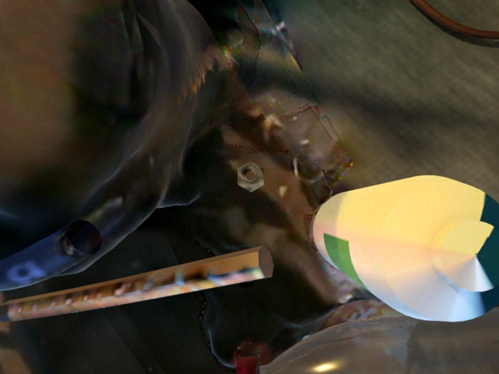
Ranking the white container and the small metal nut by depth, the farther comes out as the small metal nut.
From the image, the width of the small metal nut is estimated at 2.0 cm.
